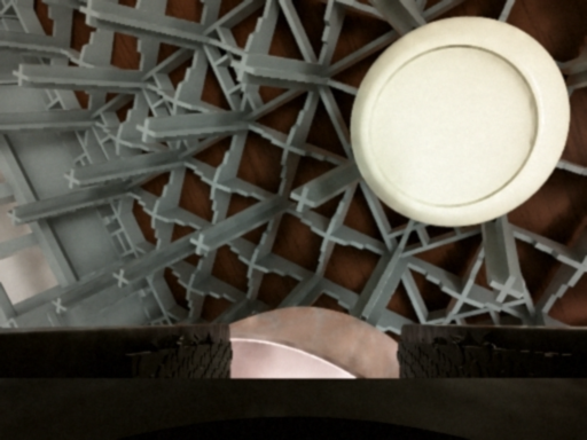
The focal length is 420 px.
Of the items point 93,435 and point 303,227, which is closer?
point 93,435

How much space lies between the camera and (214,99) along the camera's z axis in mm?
274

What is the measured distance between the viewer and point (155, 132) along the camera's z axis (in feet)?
0.589

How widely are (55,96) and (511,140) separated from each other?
0.309 meters

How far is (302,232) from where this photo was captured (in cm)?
27.3

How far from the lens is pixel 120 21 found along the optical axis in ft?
0.612

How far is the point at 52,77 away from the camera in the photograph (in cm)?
21.1

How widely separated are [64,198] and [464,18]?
235 millimetres

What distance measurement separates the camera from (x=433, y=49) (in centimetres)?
11.3

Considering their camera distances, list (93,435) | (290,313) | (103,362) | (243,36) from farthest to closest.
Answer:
1. (243,36)
2. (290,313)
3. (103,362)
4. (93,435)

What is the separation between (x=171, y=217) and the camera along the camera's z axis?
0.282 meters

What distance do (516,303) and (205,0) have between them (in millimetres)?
232

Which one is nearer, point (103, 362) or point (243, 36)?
point (103, 362)

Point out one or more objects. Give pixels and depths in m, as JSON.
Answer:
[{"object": "grey dishwasher rack", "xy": [76, 259], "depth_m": 0.293}]

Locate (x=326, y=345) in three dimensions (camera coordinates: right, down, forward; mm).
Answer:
(9, 35, 117)

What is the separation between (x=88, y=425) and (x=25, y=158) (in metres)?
0.327

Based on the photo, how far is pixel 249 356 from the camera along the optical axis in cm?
18.3

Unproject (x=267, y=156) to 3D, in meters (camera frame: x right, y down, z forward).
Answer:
(-0.016, -0.040, 0.269)
